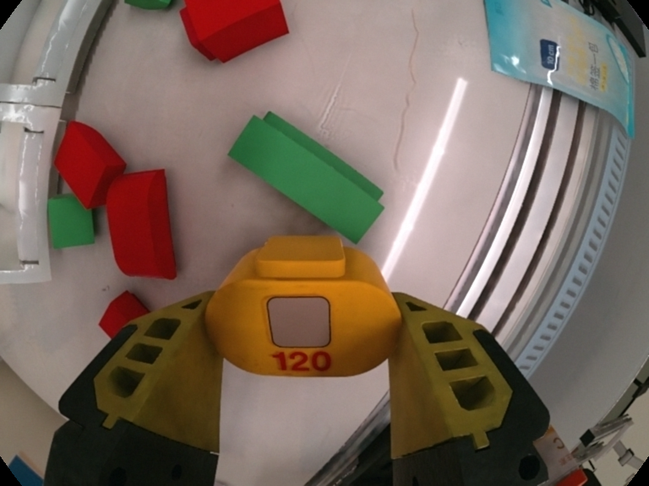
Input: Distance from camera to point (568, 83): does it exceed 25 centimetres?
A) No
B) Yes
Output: A) No
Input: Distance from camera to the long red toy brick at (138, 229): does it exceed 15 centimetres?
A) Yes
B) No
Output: B) No
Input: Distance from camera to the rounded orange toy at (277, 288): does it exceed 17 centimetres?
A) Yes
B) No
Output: B) No
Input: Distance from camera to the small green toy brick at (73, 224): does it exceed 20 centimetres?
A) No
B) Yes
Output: A) No
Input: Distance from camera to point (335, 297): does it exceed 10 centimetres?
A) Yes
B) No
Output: B) No
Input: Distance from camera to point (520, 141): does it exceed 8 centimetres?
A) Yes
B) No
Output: A) Yes
